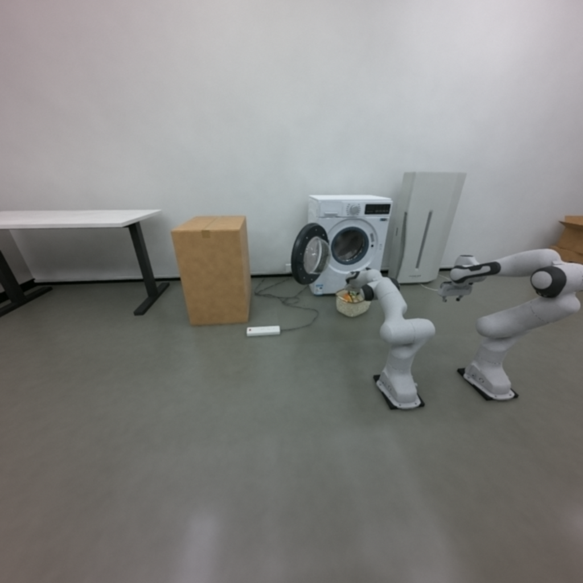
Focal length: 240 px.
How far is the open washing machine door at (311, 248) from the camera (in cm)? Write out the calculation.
True span ≈ 46.2 cm
Edge pixels: (311, 222), (311, 283)
Apparent span = 283 − 222 = 61 px
Depth = focal length × true span ÷ apparent span = 240 × 46.2 ÷ 61 = 181.8 cm
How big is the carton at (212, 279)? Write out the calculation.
True span ≈ 86.0 cm
Edge pixels: (207, 215), (216, 324)
Apparent span = √((216 − 207)² + (324 − 215)²) = 109 px
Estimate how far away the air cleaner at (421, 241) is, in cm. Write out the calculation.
True span ≈ 100.6 cm
Edge pixels: (414, 282), (435, 171)
Apparent span = √((435 − 414)² + (282 − 171)²) = 113 px
Depth = focal length × true span ÷ apparent span = 240 × 100.6 ÷ 113 = 213.7 cm
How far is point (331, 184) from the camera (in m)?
2.29
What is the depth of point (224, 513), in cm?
78.2
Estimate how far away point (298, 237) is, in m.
1.62
